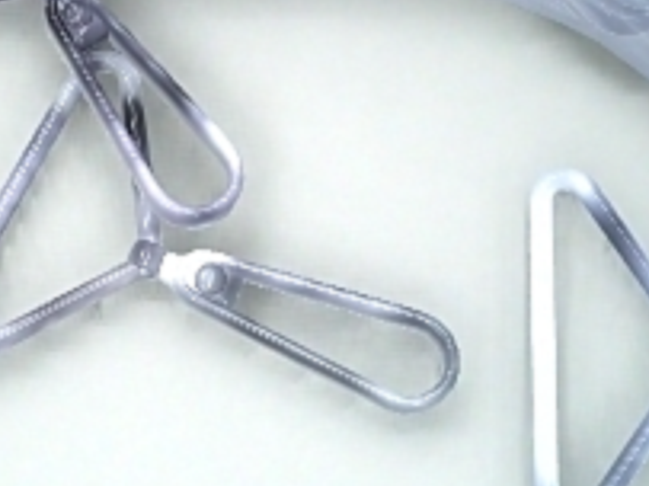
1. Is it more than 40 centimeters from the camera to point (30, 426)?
no
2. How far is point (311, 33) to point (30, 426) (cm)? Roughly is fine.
7
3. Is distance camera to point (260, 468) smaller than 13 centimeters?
no
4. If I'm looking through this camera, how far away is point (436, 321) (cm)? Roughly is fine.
23
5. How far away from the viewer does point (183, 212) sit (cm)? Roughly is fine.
23
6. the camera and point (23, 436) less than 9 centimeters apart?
no
